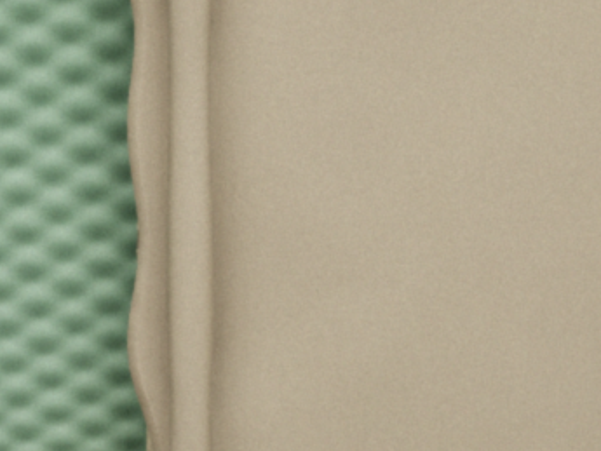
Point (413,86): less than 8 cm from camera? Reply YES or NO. NO.
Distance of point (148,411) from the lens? 16.5 cm.
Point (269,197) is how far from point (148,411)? 3.8 cm.
